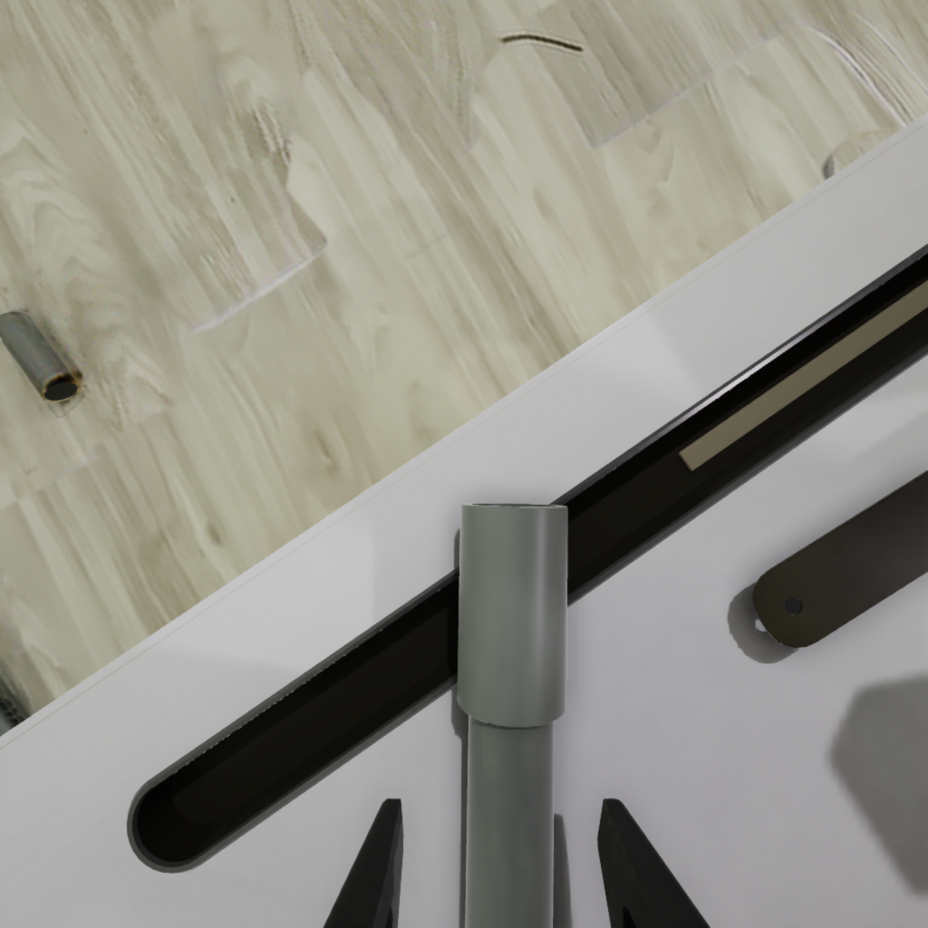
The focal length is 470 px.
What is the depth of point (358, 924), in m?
0.067
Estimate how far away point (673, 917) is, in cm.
6.8
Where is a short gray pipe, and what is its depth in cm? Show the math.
Location: (534, 623)
Opposite edges: (468, 715), (560, 716)
Size in pixels = √((560 − 468)² + (716 − 715)²) = 92 px
True size ≈ 2.1 cm
Depth = focal length × true size / size in pixels = 470 × 2.1 / 92 = 10.7 cm
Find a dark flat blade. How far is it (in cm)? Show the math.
Location: (883, 561)
Opposite edges: (833, 529), (879, 602)
Size in pixels = √((879 − 833)² + (602 − 529)²) = 86 px
True size ≈ 2.1 cm
Depth = focal length × true size / size in pixels = 470 × 2.1 / 86 = 11.5 cm
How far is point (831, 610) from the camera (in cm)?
11.9
